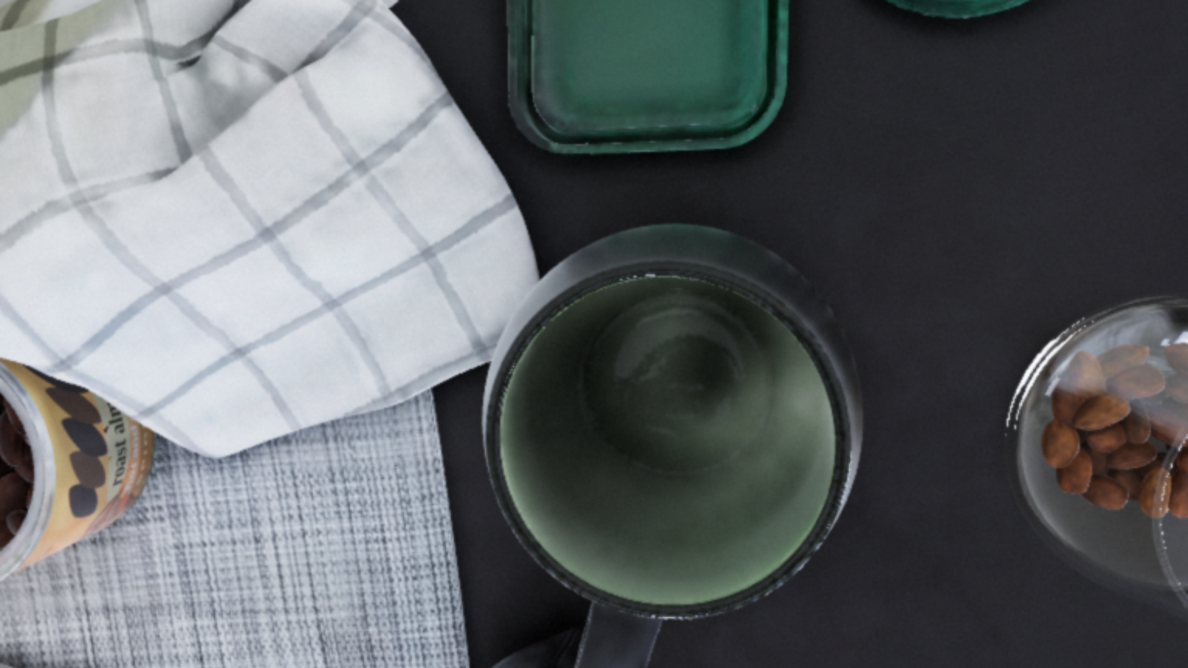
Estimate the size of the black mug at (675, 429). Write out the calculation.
True size: about 9.7 cm
Edges: (601, 239), (744, 605)
Size in the image = sqrt((744 - 601)^2 + (605 - 239)^2) = 393 px
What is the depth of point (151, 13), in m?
0.31
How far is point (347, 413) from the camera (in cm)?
35.5
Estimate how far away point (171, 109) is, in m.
0.31
